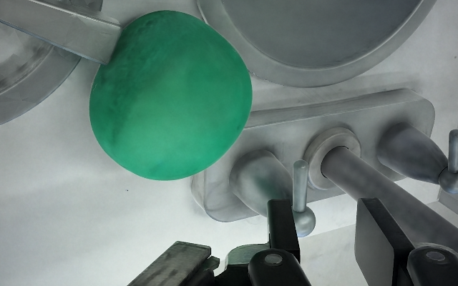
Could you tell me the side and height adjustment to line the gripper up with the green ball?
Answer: Left by 1.9 inches / up by 1.9 inches.
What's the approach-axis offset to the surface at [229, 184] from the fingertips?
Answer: 3.9 inches.
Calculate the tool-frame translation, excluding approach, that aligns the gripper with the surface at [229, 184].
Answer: Left by 1.2 inches / down by 1.0 inches.
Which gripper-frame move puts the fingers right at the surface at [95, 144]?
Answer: Left by 3.7 inches / up by 0.1 inches / forward by 3.1 inches.
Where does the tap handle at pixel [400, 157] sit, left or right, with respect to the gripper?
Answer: Right.
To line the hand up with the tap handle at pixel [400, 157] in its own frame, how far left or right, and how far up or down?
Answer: Right by 2.7 inches / down by 0.8 inches.
